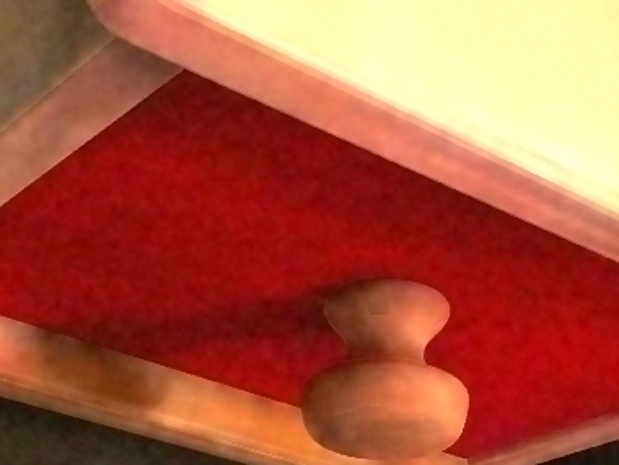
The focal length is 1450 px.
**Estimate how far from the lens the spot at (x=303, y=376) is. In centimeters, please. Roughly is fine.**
That's 24 centimetres.

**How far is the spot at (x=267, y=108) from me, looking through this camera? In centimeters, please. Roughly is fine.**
The depth is 16 centimetres.

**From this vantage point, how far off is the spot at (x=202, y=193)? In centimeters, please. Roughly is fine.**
Looks like 18 centimetres.

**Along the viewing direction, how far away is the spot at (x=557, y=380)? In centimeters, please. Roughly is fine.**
Somewhere near 23 centimetres.

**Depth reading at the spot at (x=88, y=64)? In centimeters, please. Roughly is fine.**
It's 15 centimetres away.

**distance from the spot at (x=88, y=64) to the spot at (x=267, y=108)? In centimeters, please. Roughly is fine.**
They're about 2 centimetres apart.

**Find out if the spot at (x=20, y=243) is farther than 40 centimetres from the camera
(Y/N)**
N

